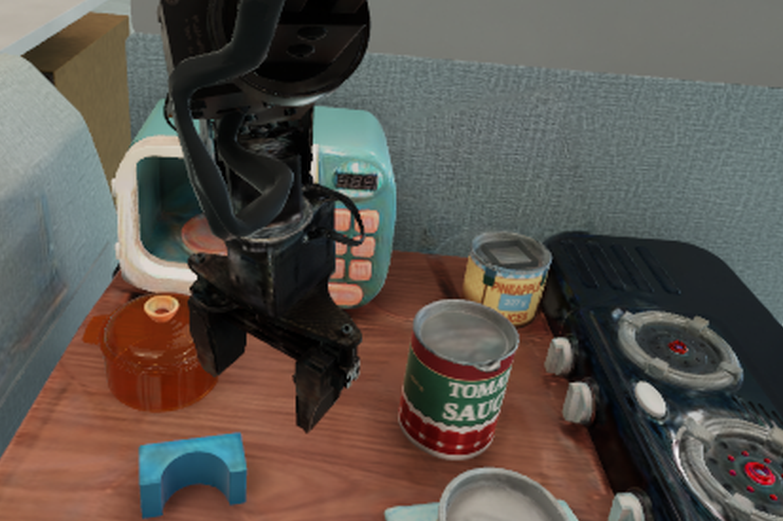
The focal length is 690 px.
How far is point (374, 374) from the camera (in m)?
0.528
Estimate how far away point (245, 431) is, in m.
0.469
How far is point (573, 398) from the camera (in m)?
0.485
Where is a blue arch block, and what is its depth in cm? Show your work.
Pixel: (158, 478)
Opposite edges: (138, 482), (246, 468)
Size in the image = √((246 - 138)² + (482 - 468)²) = 109 px
Real size ≈ 6.2 cm
Depth = focal length × real size / size in the image = 690 × 6.2 / 109 = 39.2 cm
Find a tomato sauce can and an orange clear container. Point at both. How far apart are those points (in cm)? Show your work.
Tomato sauce can: at (450, 425), depth ≈ 44.5 cm
Orange clear container: at (143, 387), depth ≈ 46.5 cm
Gap across the image ≈ 20.5 cm
Depth gap = 46.5 - 44.5 = 2.0 cm
Distance = √(gap across the image² + depth gap²) = √(20.5² + 2.0²) = 20.6 cm
